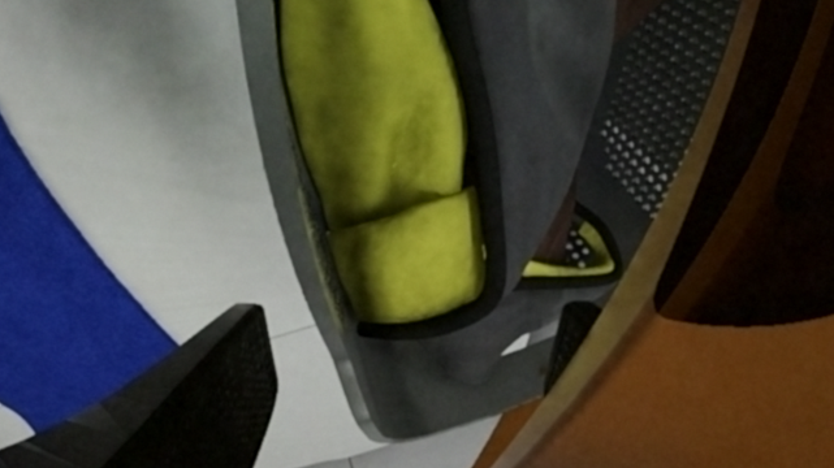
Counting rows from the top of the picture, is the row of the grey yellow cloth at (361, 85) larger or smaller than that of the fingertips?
smaller
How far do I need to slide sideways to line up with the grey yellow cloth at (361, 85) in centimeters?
left by 1.7 cm
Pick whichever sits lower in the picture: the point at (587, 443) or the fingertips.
the point at (587, 443)
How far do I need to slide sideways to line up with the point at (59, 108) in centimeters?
left by 22.2 cm
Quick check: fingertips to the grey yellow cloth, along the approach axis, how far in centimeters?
9.4 cm
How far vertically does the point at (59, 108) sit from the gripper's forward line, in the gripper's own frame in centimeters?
up by 3.8 cm
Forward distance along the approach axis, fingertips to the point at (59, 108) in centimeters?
15.9 cm
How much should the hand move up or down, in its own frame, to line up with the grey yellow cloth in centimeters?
up by 4.1 cm
